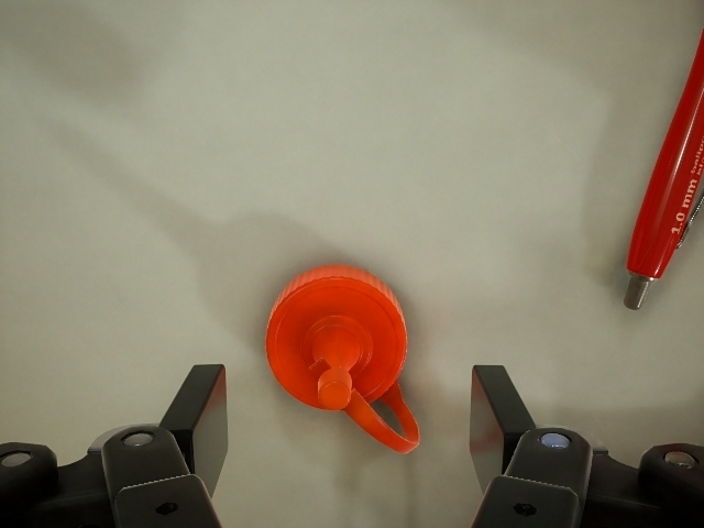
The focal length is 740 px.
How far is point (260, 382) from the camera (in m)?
0.234
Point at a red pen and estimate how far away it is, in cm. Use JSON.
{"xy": [644, 262], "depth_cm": 21.5}
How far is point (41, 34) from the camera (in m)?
0.211
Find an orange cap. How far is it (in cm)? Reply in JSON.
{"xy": [363, 347], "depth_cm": 21.3}
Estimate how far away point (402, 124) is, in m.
0.217
